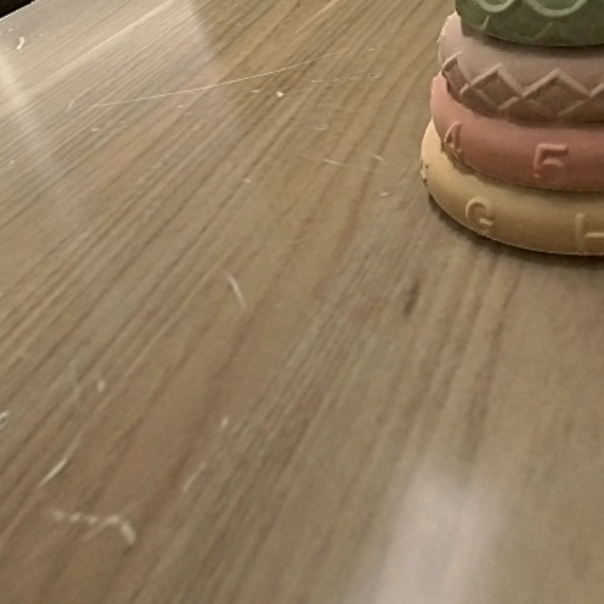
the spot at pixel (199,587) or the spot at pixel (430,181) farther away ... The spot at pixel (430,181)
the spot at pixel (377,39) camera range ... 33.9 centimeters
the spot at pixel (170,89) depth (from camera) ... 33.5 centimeters
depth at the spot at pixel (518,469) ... 14.6 centimeters
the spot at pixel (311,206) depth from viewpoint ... 23.6 centimeters
